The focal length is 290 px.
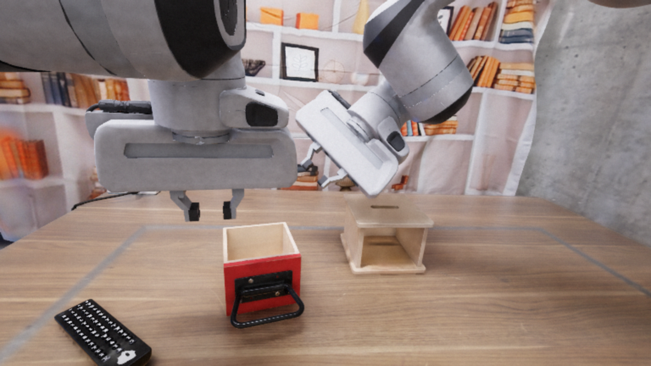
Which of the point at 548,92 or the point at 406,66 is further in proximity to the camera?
the point at 548,92

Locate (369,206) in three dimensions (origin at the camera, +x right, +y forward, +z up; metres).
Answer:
(0.091, 0.593, -0.048)

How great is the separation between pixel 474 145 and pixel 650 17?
0.522 meters

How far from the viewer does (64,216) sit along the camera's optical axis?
70.0 centimetres

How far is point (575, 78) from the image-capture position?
95.5 centimetres

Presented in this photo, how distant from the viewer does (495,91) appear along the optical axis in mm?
983

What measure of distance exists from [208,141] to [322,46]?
685mm

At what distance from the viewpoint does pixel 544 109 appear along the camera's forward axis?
42.14 inches

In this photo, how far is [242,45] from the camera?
8.34 inches

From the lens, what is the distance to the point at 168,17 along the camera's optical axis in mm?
145

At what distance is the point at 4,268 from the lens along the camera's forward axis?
50.6 centimetres

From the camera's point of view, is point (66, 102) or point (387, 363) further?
point (66, 102)

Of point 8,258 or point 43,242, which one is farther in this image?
point 43,242

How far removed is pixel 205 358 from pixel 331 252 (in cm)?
31.1

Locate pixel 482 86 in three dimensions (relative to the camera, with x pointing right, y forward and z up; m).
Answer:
(0.531, 0.964, 0.325)

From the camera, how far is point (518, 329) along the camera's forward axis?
0.447 metres

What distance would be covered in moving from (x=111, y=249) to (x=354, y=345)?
20.41 inches
